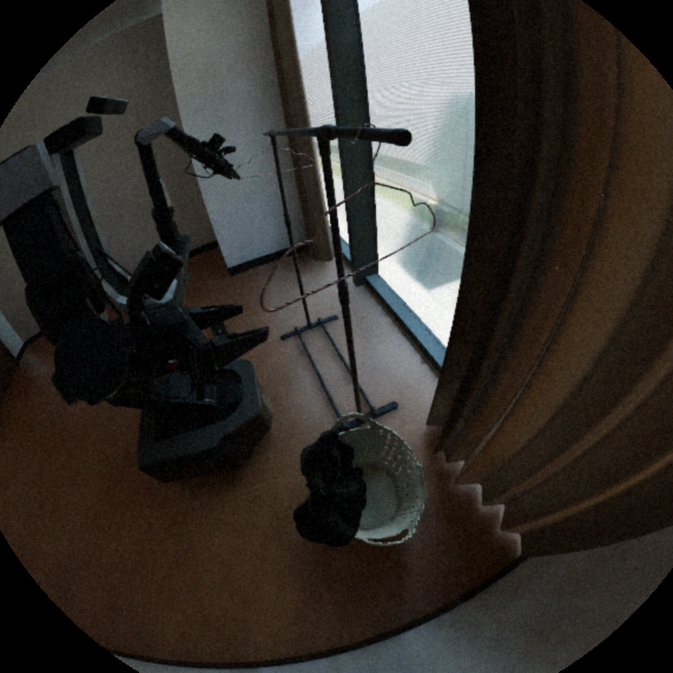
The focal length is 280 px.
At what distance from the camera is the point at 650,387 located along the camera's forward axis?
0.861ft

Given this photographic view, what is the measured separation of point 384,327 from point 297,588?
1400mm

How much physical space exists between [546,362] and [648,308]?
22.1cm

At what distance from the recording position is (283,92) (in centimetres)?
127.4

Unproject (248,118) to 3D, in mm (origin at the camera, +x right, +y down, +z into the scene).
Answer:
(-652, -1540, 1477)

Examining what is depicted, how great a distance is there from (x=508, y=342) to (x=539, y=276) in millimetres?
181

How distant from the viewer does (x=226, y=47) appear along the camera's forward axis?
103.3cm

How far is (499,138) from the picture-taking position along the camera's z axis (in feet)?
1.15

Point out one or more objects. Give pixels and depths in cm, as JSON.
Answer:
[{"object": "black shirt", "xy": [334, 460], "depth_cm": 79.5}, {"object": "white laundry basket", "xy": [382, 475], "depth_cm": 102.0}, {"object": "black garment", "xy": [334, 502], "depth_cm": 71.2}, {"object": "clothes rack", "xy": [345, 301], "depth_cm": 71.0}]

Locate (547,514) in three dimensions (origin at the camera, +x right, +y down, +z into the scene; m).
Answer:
(0.567, 0.496, 0.490)

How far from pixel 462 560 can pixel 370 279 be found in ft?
5.52

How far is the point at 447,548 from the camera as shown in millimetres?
764

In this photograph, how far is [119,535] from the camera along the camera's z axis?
0.83m

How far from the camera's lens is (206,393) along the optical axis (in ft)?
3.31

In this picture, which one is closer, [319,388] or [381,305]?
[319,388]

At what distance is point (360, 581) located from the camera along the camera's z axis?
2.390 feet

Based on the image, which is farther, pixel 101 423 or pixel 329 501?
pixel 101 423

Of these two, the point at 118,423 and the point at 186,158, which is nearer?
the point at 118,423
